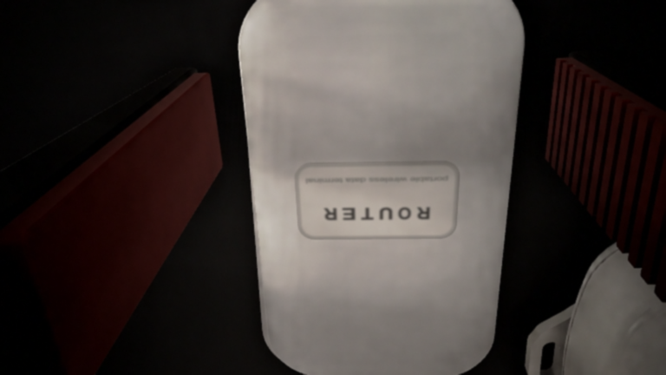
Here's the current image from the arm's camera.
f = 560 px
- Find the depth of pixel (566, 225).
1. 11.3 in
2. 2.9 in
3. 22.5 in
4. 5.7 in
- 4. 5.7 in
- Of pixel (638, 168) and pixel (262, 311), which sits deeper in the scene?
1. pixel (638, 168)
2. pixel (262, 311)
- 2. pixel (262, 311)
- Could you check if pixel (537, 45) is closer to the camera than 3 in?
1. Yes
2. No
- 2. No
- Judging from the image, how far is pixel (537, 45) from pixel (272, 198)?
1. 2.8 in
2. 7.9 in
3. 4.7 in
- 1. 2.8 in
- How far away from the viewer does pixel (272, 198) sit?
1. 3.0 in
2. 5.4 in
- 2. 5.4 in
